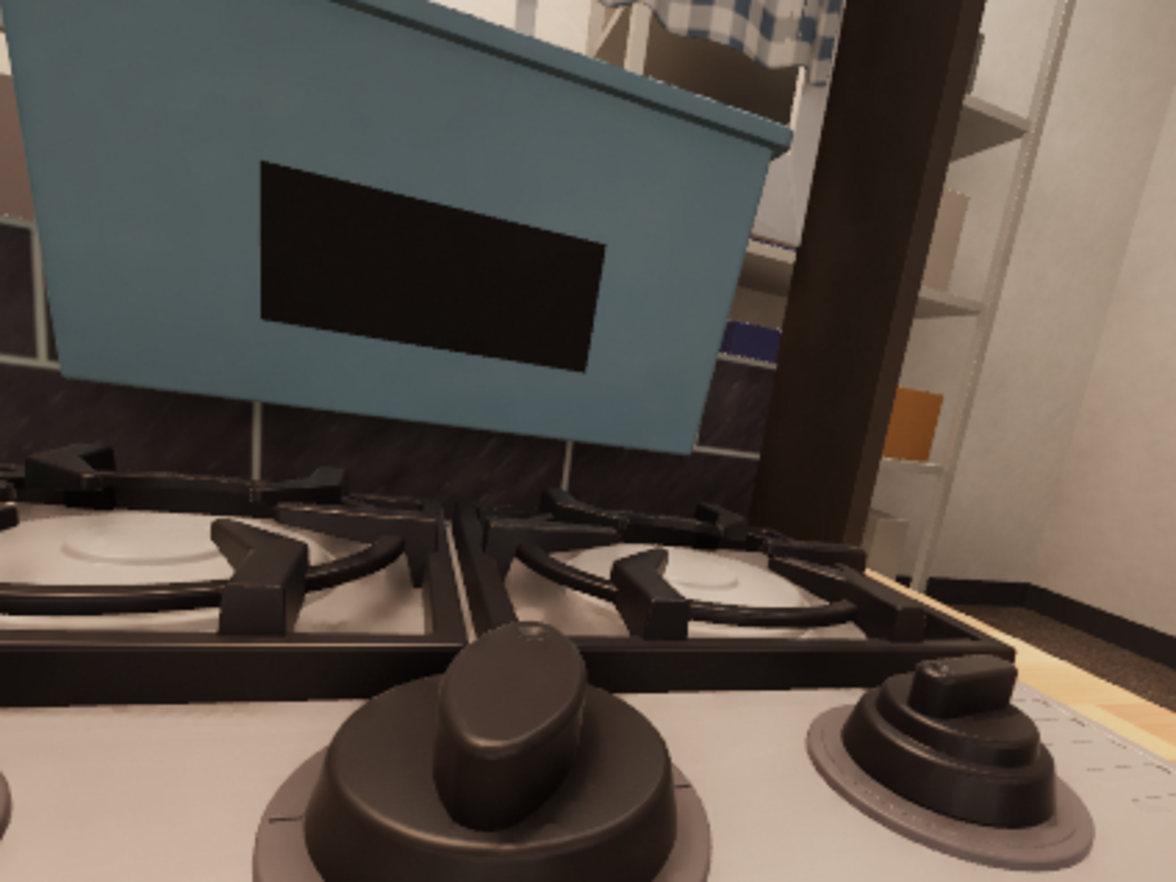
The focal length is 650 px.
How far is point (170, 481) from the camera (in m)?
0.195
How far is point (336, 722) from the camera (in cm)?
10.7
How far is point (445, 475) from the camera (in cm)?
29.2
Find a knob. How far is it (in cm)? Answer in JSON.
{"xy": [1005, 780], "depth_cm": 10.3}
